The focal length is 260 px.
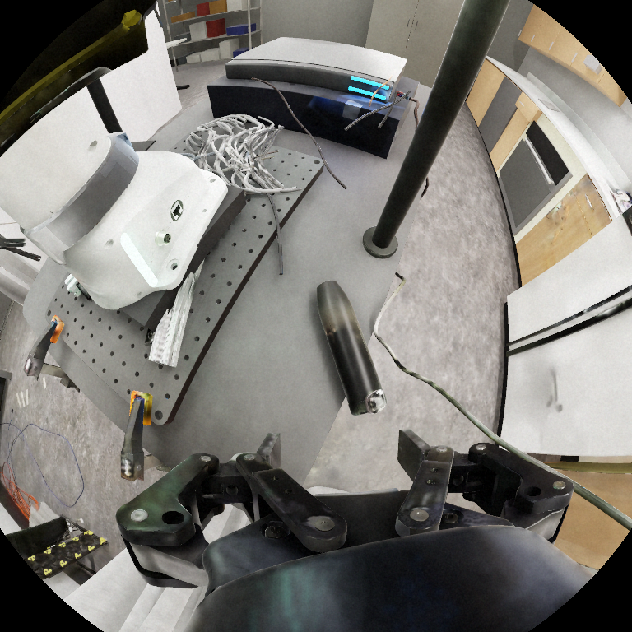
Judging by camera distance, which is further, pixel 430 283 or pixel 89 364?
pixel 430 283

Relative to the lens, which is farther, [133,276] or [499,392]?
[499,392]

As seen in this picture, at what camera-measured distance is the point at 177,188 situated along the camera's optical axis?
0.735ft

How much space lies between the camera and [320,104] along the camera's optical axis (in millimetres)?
358

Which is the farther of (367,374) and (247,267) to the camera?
(247,267)

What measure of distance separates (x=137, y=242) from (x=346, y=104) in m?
0.390

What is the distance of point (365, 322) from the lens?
31.5cm

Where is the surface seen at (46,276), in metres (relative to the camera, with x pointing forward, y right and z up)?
(0.302, -0.507, 0.073)

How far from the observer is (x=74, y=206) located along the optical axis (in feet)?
0.401

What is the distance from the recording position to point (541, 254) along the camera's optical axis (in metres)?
1.109

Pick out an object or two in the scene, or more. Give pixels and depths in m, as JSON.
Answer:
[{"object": "silver-topped slab", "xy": [274, 62], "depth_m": 0.328}, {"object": "dark cylinder", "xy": [370, 390], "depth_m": 0.249}]

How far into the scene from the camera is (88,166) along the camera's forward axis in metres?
0.119

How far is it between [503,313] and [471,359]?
41.2 centimetres

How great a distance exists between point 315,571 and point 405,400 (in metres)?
1.220

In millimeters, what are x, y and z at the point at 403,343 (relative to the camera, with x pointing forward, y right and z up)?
(1206, 420, -132)

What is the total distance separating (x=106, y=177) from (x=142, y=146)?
445mm

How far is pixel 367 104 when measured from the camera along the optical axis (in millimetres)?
345

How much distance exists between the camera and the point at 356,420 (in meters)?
1.072
